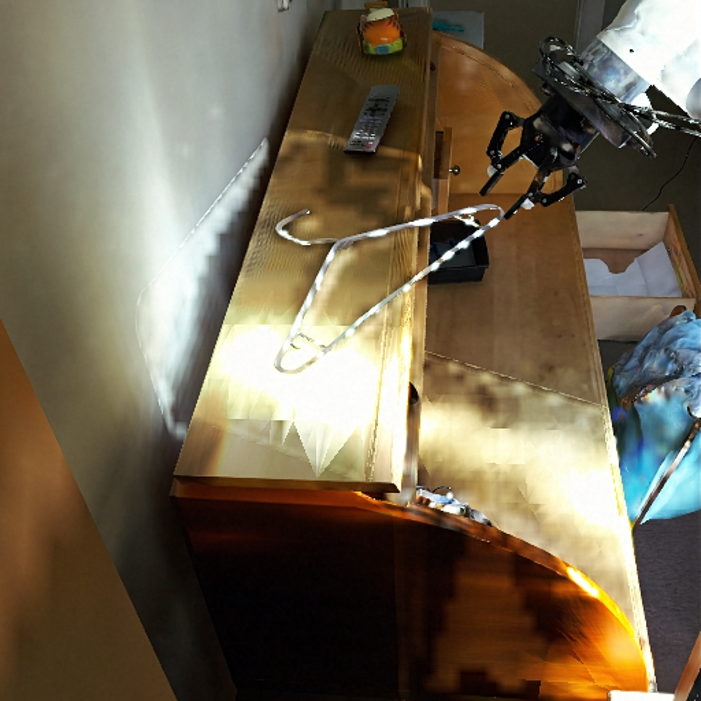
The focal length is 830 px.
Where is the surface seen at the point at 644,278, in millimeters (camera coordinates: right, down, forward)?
(687, -168, 1938)

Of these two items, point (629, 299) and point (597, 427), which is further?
point (629, 299)

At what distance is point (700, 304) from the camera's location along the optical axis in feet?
5.596

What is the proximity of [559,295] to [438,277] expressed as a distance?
0.246 metres

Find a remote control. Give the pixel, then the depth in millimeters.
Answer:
(377,112), 1359 millimeters

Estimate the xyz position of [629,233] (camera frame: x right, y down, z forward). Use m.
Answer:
(0.674, -0.283, 2.002)

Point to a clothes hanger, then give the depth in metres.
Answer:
[483, 229], 1.131 metres

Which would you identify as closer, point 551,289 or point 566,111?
point 566,111

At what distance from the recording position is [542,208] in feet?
6.260

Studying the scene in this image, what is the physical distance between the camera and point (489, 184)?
1.059m

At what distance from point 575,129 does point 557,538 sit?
2.013 ft

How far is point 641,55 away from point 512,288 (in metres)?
0.793

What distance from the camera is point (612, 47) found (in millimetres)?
944

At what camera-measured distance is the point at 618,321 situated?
1.777 metres

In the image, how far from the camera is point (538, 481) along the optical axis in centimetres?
133.8

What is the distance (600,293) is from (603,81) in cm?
100.8

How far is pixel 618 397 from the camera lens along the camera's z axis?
1.558 m

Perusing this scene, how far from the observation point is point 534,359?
1546 mm

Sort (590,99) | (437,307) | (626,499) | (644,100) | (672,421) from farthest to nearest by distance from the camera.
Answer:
1. (437,307)
2. (626,499)
3. (672,421)
4. (644,100)
5. (590,99)
